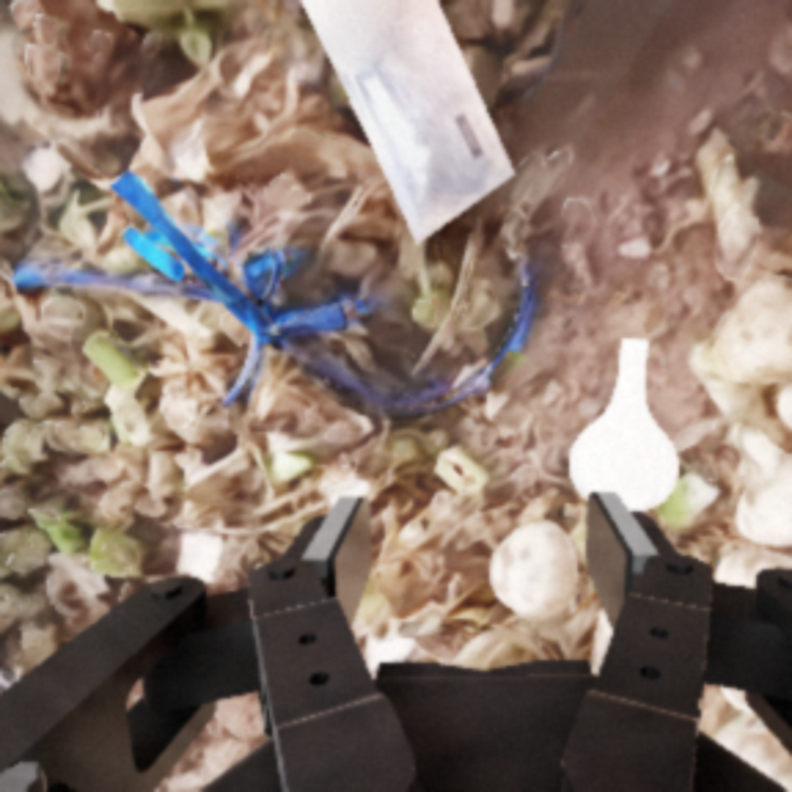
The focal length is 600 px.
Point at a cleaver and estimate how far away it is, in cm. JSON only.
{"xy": [413, 39], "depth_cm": 23.8}
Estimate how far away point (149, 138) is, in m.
0.252
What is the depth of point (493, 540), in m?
0.288
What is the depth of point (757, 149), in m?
0.263
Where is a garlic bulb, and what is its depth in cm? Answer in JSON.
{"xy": [543, 570], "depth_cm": 25.7}
